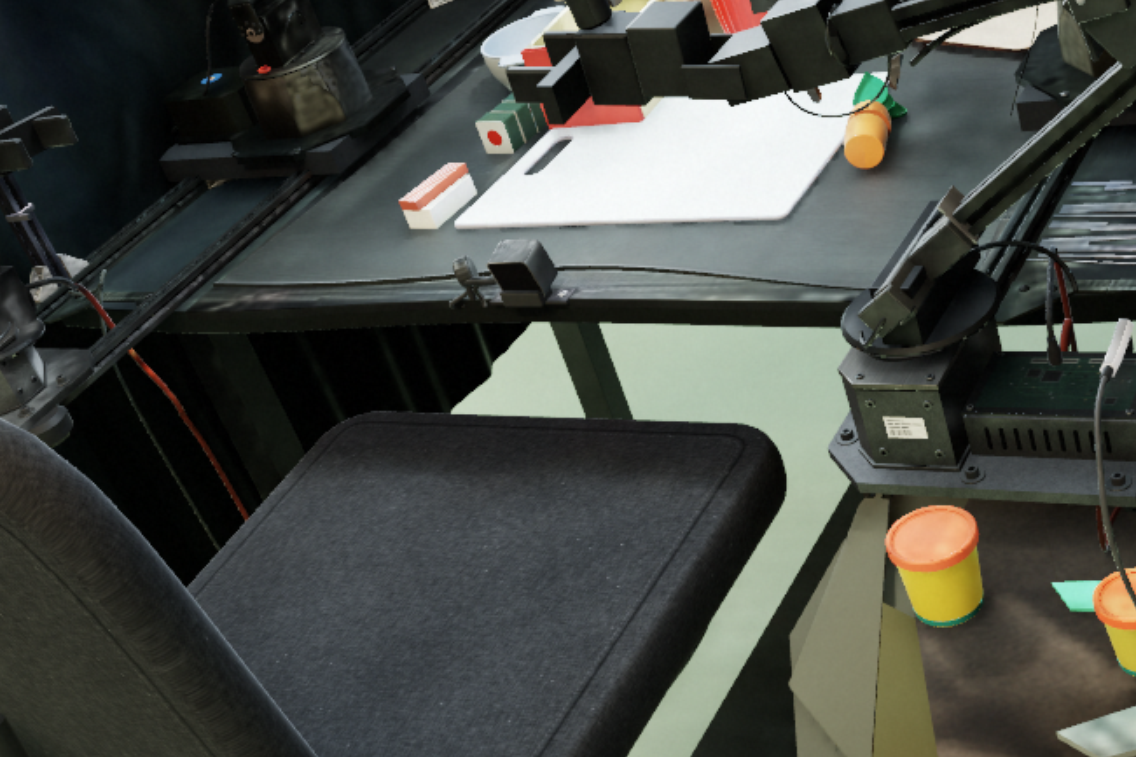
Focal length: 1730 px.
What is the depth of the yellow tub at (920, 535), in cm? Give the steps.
Physical size ≈ 8.8 cm
Edges: (929, 507), (940, 627)
Size in the image = √((940 − 929)² + (627 − 507)²) = 121 px
Depth = focal length × physical size / size in the image = 1730 × 8.8 / 121 = 125.8 cm
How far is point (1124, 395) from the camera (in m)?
1.052
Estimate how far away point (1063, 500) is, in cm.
104.7
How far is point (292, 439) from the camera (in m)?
2.029
